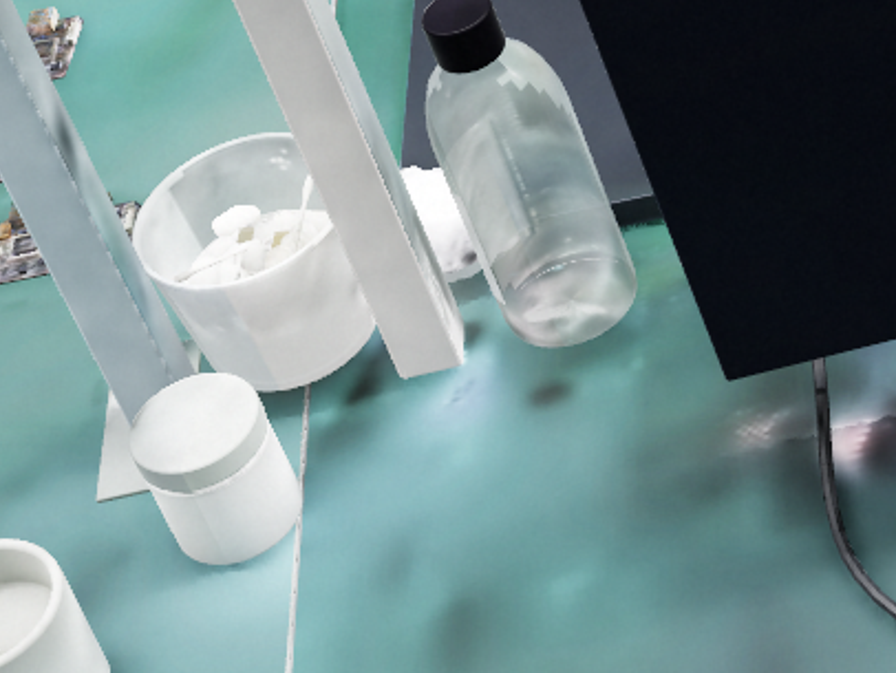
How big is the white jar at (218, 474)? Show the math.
Real span ≈ 8.8 cm
Endpoints: (173, 383), (259, 555)
Apparent span = √((259 − 173)² + (555 − 383)²) = 192 px
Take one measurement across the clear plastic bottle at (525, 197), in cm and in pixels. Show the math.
Real span ≈ 6.5 cm
Endpoints: (463, 221), (597, 170)
Apparent span = √((597 − 463)² + (221 − 170)²) = 143 px
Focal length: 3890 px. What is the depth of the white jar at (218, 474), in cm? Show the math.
Depth = focal length × real span / apparent span = 3890 × 8.8 / 192 = 178.3 cm
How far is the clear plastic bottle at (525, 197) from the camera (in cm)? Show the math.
Depth = focal length × real span / apparent span = 3890 × 6.5 / 143 = 176.8 cm
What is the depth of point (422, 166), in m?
1.92
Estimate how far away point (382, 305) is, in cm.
180.4
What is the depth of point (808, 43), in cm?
155.4
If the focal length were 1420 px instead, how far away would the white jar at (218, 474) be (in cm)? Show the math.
Depth = focal length × real span / apparent span = 1420 × 8.8 / 192 = 65.1 cm
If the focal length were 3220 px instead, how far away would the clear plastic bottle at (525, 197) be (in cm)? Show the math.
Depth = focal length × real span / apparent span = 3220 × 6.5 / 143 = 146.4 cm
